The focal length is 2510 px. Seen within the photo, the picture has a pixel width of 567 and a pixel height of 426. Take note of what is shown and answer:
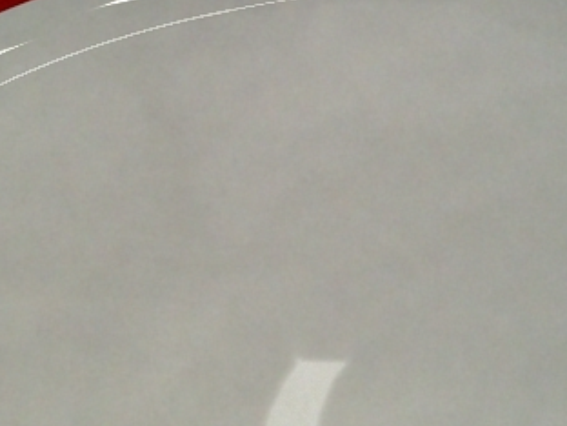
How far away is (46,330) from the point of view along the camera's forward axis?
264 mm

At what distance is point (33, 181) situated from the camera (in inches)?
11.56

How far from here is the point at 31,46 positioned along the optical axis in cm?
32.3

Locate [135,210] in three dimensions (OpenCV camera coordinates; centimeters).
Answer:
(-1.7, 0.0, 28.4)

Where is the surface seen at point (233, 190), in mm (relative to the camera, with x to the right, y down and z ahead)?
(-6, -3, 285)

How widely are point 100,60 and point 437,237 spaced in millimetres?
67

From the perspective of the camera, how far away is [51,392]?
0.254 meters

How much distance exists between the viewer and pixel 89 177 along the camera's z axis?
0.292 meters

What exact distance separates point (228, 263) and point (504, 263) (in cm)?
3.0

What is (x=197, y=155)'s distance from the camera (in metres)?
0.293

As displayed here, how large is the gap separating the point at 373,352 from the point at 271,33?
0.254 feet

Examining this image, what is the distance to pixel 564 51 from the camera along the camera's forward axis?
30.4 centimetres

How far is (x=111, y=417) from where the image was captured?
248mm

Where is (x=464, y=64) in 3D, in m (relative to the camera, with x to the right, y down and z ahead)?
(0.022, -0.018, 0.304)

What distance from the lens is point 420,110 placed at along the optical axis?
295 mm

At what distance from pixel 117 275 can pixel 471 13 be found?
69mm

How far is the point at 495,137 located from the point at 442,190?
1.3 centimetres
